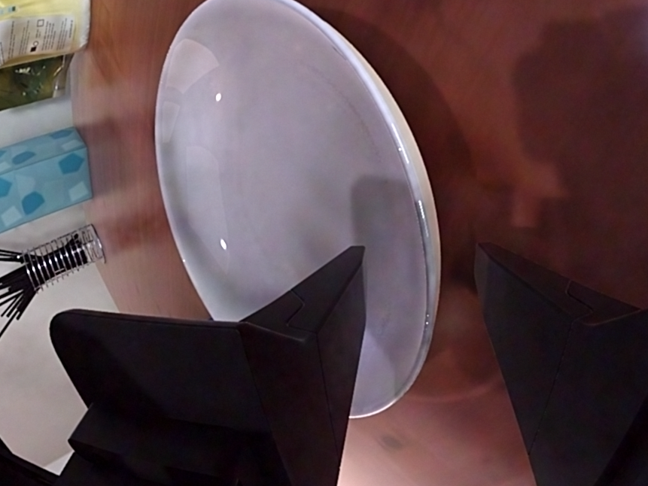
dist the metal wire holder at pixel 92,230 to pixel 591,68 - 0.819m
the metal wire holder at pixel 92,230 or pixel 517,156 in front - pixel 517,156
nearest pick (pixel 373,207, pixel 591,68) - pixel 591,68
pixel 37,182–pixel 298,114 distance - 0.568m
